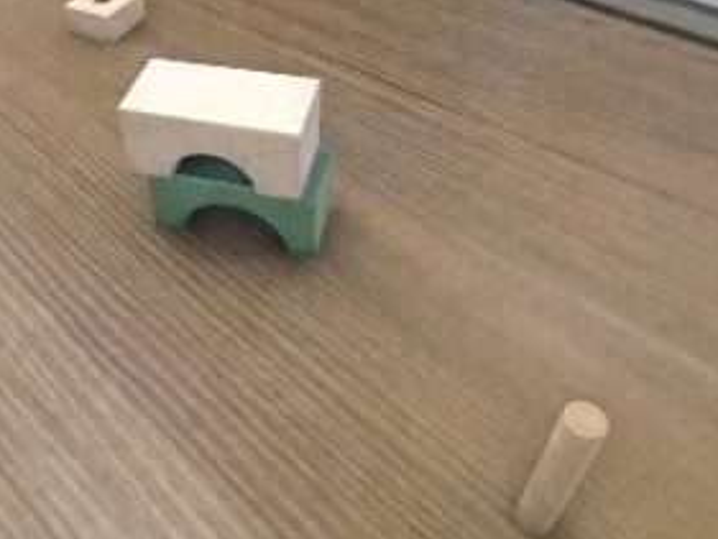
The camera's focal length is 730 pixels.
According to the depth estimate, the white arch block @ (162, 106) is 221 millimetres from the camera.
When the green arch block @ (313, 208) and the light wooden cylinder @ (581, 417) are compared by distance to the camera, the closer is the light wooden cylinder.
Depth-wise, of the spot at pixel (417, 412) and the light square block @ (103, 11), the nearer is the spot at pixel (417, 412).
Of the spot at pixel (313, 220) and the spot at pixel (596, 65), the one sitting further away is the spot at pixel (596, 65).
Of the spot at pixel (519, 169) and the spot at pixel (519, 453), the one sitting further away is the spot at pixel (519, 169).
